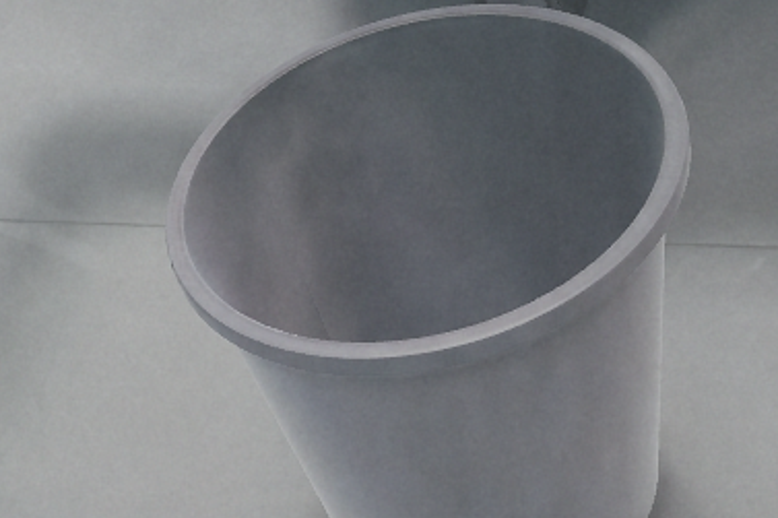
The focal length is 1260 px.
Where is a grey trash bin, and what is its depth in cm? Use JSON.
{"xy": [325, 242], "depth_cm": 68.4}
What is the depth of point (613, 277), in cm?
47.9
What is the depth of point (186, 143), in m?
1.011
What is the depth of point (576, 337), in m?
0.505
